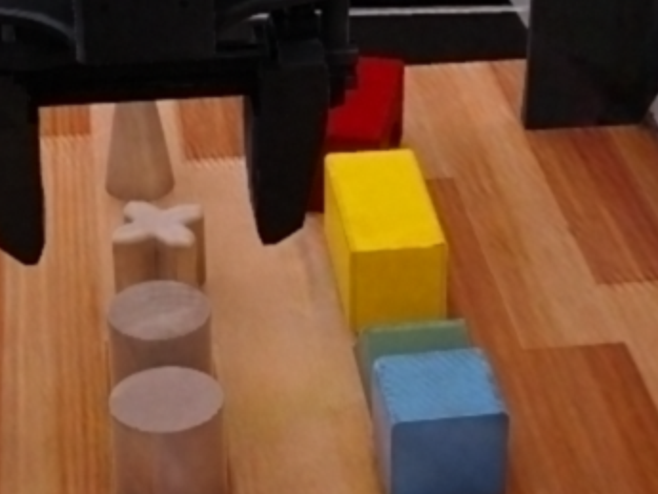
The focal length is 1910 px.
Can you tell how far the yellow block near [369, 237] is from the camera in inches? 21.9 inches
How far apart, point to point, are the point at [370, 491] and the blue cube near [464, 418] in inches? 1.4 inches
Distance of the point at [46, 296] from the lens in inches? 23.0 inches
